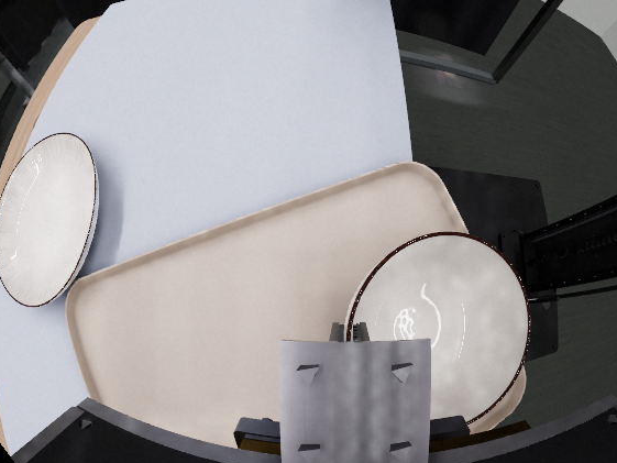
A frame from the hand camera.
end effector lateral offset to the white plate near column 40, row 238:
317 mm to the left.
the white plate vertical misalignment, end effector frame:
37 mm up.
forward distance from the jaw tips along the gripper's axis to the white plate:
23 mm.
